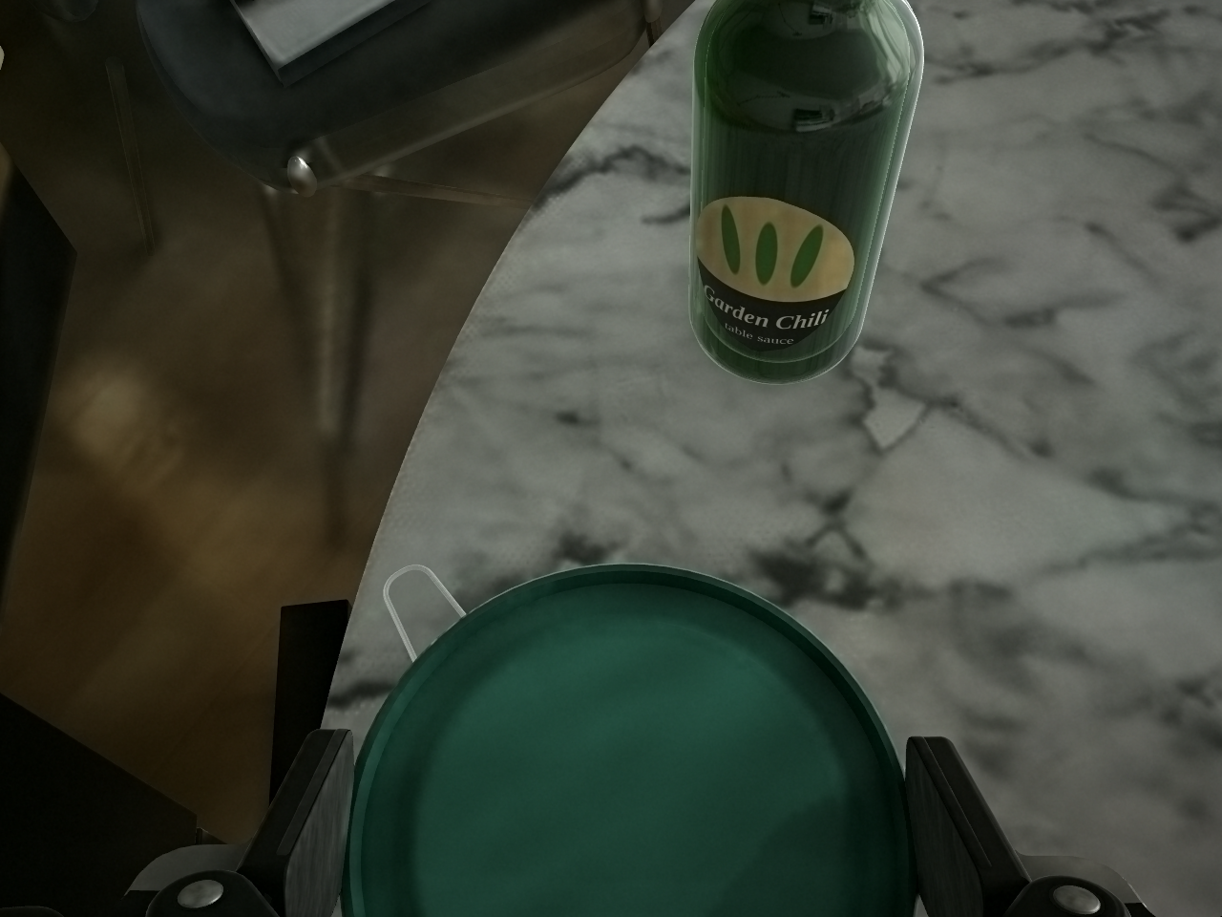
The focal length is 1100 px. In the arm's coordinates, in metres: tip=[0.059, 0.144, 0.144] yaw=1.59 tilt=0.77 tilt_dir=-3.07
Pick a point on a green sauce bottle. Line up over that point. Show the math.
Green sauce bottle: at (768, 263)
Spot straight below the gripper: (634, 816)
Offset right in the picture ~ 0.033 m
Offset up in the picture ~ 0.113 m
Picture right, in the arm's axes = (cos(yaw), sin(yaw)) = (cos(1.59), sin(1.59)) = (-0.019, 1.000)
Picture up, in the arm's axes = (-sin(yaw), cos(yaw)) = (-1.000, -0.019)
Move = offset right * picture right + offset up * picture up = 0.033 * (-0.019, 1.000) + 0.113 * (-1.000, -0.019) = (-0.114, 0.031) m
Target = tip + move = (0.059, 0.144) + (-0.114, 0.031) = (-0.055, 0.175) m
Distance to move = sqrt((-0.114)**2 + 0.031**2) = 0.118 m
Lined up already (within 0.02 m)? 0.118 >= 0.02, so no
